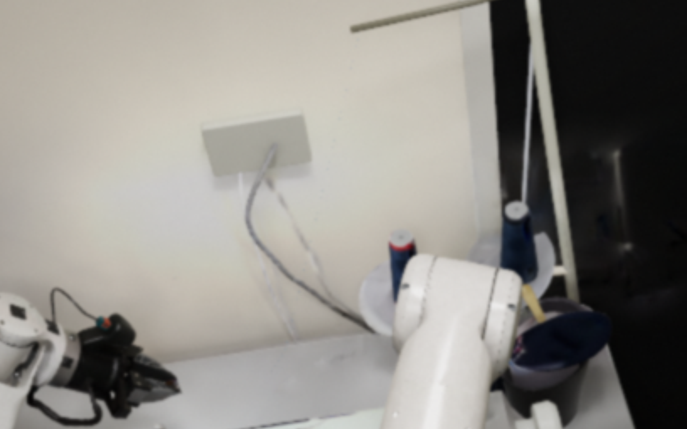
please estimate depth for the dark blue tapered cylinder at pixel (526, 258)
1.699 metres.

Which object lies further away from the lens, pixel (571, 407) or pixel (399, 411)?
Pixel (571, 407).

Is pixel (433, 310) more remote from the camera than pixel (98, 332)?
No.

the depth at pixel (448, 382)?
1.088 metres.

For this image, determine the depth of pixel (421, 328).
1.123 metres.

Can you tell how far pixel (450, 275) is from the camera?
1.146 metres.

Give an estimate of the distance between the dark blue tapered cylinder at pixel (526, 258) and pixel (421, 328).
0.604 metres.

